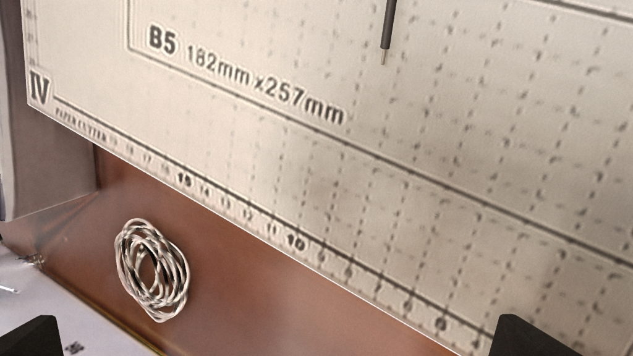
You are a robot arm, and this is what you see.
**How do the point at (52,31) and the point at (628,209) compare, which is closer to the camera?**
the point at (628,209)

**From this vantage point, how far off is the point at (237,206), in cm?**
Roughly 17.9 centimetres from the viewpoint.

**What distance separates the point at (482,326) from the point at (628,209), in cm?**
It comes to 4.8 centimetres.

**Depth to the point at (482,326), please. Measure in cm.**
Depth: 13.8 centimetres.

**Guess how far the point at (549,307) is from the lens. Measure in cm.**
12.6 centimetres.

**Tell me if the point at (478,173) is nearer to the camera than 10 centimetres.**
No.

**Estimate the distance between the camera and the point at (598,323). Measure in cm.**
12.1 centimetres or so.

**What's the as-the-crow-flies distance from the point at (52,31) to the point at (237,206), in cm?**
They're about 10.9 centimetres apart.

